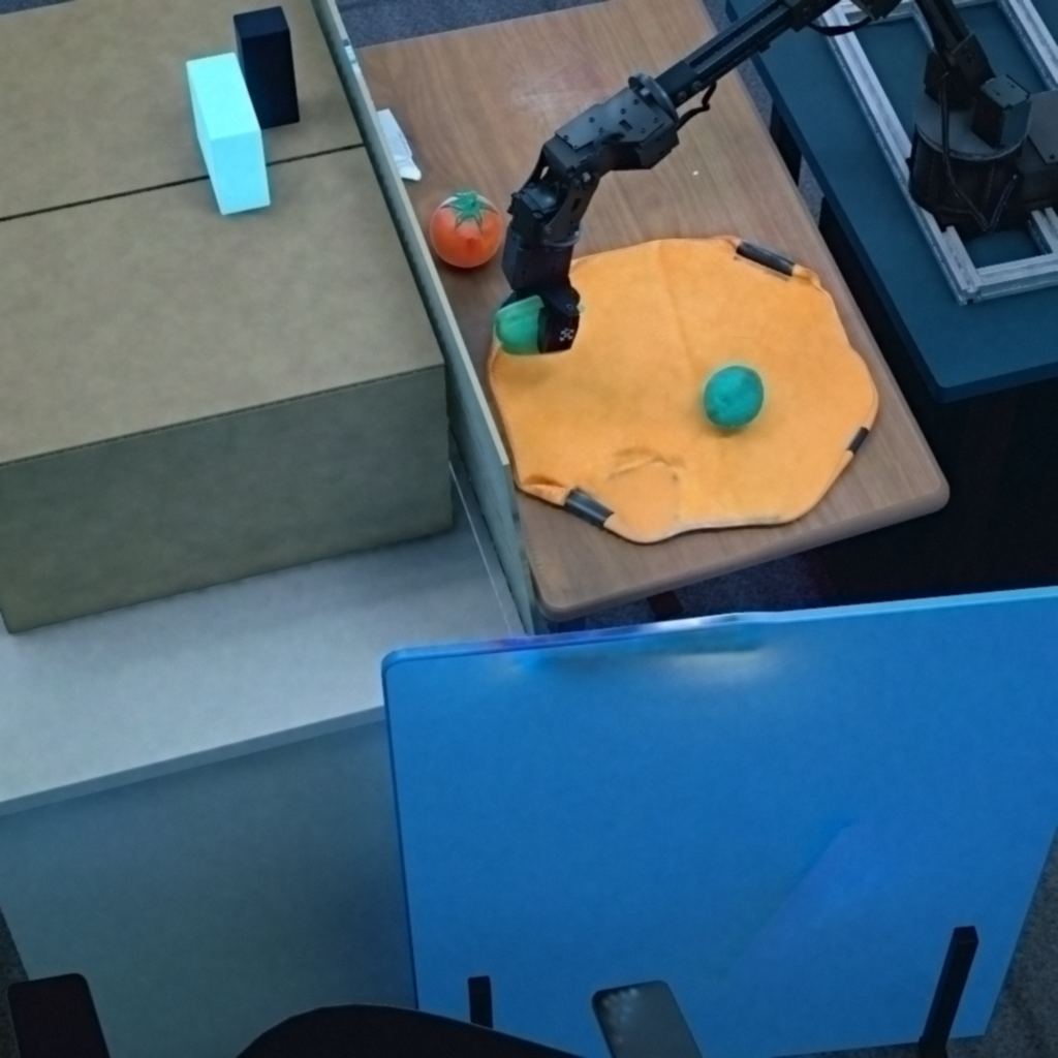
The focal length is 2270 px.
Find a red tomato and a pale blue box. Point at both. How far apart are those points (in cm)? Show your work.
Red tomato: pixel (471, 214), depth ≈ 187.4 cm
Pale blue box: pixel (211, 80), depth ≈ 179.0 cm
Offset in the image plane ≈ 22.3 cm
Depth offset = 187.4 − 179.0 = 8.4 cm
Total distance = √(offset in the image plane² + depth offset²) = √(22.3² + 8.4²) = 23.8 cm
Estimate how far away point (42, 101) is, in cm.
189.5
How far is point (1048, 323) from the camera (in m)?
1.918
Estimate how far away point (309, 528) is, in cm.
182.2
